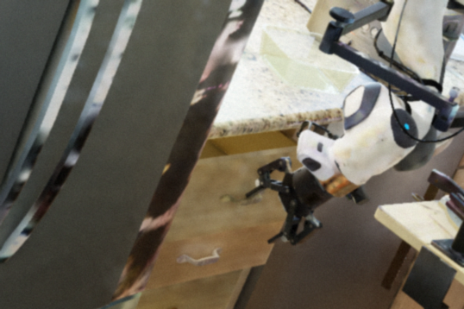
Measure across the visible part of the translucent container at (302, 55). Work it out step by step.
True size: about 19.3 cm
Opposite edges: (259, 52), (359, 70)
Apparent size = sqrt((359 - 259)^2 + (70 - 52)^2) = 102 px
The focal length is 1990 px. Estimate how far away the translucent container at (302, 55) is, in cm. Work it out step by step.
Distance = focal length * true size / apparent size = 1990 * 19.3 / 102 = 376.5 cm
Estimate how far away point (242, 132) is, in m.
3.512
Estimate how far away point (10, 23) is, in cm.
265.9
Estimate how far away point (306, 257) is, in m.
4.031
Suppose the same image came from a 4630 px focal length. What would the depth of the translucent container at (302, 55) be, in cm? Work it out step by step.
Distance = focal length * true size / apparent size = 4630 * 19.3 / 102 = 876.1 cm
